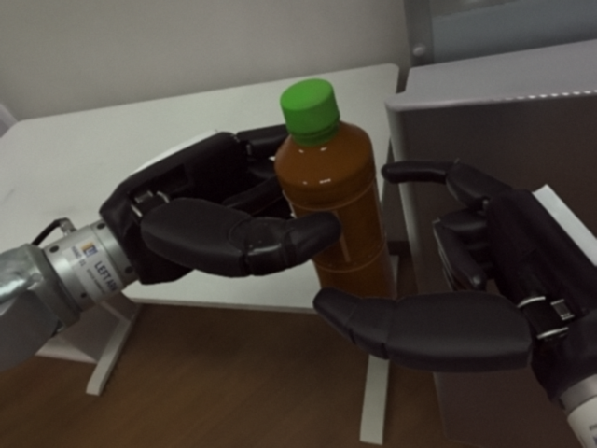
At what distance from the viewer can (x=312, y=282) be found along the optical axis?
23.64 inches

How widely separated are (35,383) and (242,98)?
1.373 metres

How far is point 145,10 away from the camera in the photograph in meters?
0.960

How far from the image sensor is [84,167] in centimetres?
101.6

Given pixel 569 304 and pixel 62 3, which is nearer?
pixel 569 304

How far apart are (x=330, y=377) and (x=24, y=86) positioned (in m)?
1.250

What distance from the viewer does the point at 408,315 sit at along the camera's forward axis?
0.228 metres

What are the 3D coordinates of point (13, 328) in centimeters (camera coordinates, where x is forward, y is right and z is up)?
(24.2, -16.4, -6.0)

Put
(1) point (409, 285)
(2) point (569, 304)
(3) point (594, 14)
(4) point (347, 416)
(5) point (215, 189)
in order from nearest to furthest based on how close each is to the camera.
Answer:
1. (2) point (569, 304)
2. (5) point (215, 189)
3. (3) point (594, 14)
4. (4) point (347, 416)
5. (1) point (409, 285)

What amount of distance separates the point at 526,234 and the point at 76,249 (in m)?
0.267

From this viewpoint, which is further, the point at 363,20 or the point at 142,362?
the point at 142,362

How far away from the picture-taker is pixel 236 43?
3.194 feet

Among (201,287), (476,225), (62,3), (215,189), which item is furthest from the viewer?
(62,3)

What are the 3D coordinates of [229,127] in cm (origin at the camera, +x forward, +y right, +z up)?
(93.7, -15.3, 21.5)

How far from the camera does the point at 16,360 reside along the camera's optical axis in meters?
0.252

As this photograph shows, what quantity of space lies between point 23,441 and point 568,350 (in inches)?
69.86

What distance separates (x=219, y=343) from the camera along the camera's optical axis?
4.794ft

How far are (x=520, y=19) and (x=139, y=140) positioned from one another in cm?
88.8

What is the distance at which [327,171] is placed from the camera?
9.28 inches

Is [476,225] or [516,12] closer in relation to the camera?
[476,225]

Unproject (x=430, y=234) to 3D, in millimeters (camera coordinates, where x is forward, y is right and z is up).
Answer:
(457, 144, -12)

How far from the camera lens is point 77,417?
1436 mm

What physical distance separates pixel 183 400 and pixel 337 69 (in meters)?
1.108
